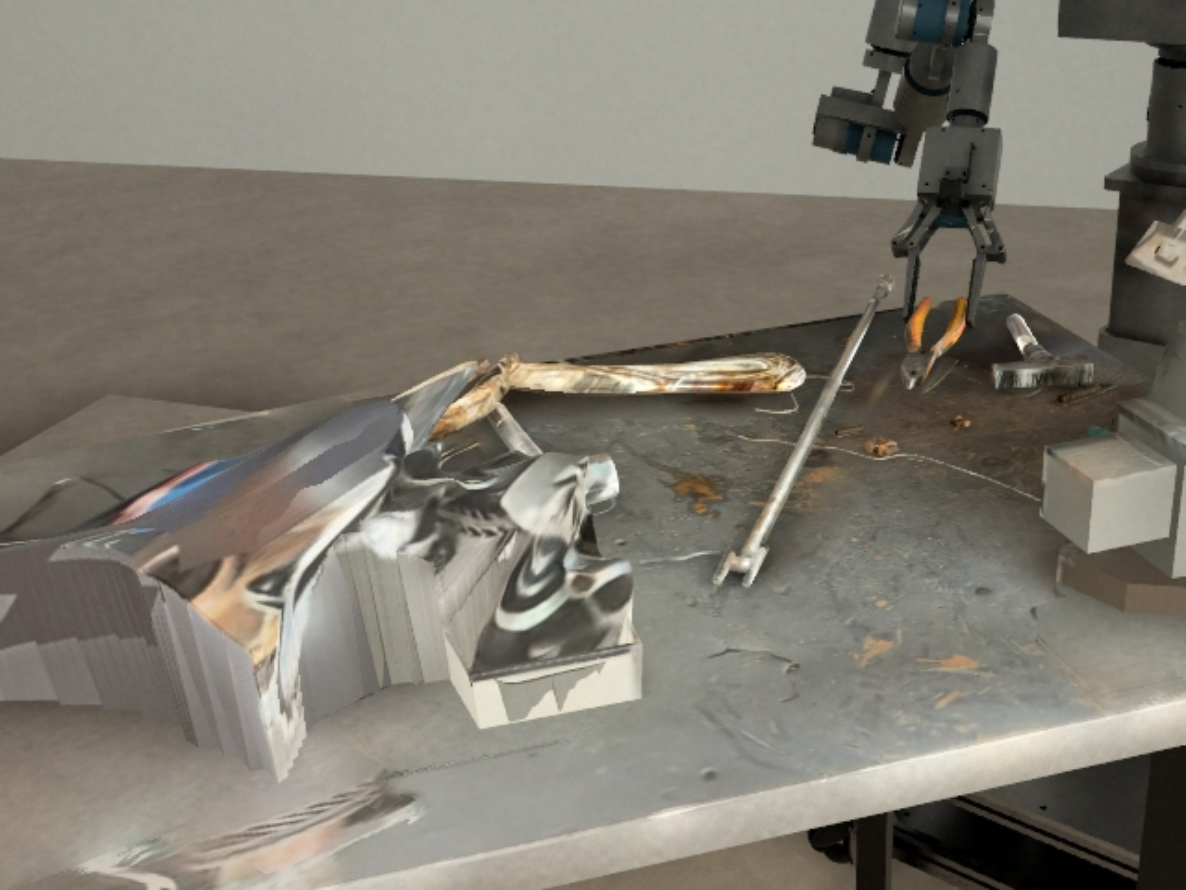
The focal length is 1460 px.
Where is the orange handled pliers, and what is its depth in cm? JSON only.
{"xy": [912, 360], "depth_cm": 148.6}
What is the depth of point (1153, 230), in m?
1.17
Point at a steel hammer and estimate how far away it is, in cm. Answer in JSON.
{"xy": [1040, 360], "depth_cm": 154.0}
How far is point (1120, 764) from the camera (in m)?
1.93
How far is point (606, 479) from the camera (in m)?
1.33
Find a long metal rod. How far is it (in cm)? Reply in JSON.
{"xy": [779, 495], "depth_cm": 131.5}
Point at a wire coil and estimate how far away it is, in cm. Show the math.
Pixel: (536, 377)
Endpoints: (509, 379), (803, 372)
Apparent span = √((803 − 509)² + (379 − 372)²) = 294 px
Actual span ≈ 30.6 cm
Depth = focal length × actual span / apparent span = 1460 × 30.6 / 294 = 152.0 cm
